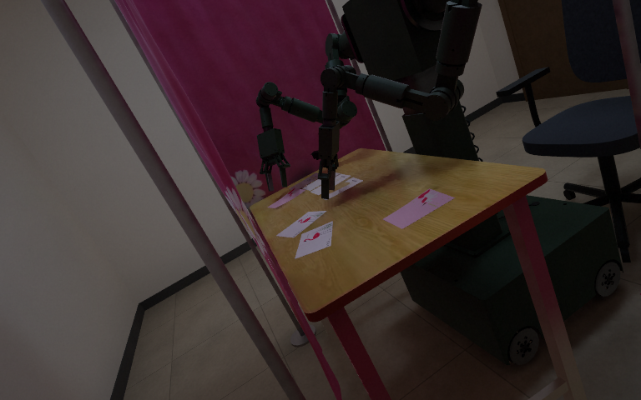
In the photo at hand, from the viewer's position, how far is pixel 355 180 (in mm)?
1255

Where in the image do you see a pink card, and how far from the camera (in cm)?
(423, 202), 84.9 cm

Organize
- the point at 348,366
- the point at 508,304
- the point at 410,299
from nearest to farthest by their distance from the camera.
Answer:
the point at 508,304 < the point at 348,366 < the point at 410,299

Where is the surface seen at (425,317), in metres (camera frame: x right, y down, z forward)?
(0.456, 0.510, 1.611)

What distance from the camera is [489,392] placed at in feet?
3.869

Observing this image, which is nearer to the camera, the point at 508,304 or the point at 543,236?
the point at 508,304

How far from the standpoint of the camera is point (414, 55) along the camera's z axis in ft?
3.451

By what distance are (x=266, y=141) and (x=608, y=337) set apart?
131.6 cm

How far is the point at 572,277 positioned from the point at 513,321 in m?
0.268

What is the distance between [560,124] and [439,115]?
100.2 cm

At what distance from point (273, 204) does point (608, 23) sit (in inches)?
60.66

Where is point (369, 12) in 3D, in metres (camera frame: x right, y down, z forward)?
(0.150, -0.577, 1.134)

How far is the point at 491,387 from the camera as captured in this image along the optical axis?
1.192m

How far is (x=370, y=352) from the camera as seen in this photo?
155.9 cm

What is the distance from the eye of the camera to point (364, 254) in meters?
0.756

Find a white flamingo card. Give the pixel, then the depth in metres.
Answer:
[311, 237], 0.963 metres

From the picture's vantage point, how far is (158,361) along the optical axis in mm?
2278

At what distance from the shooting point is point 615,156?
6.938ft

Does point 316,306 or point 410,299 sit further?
point 410,299
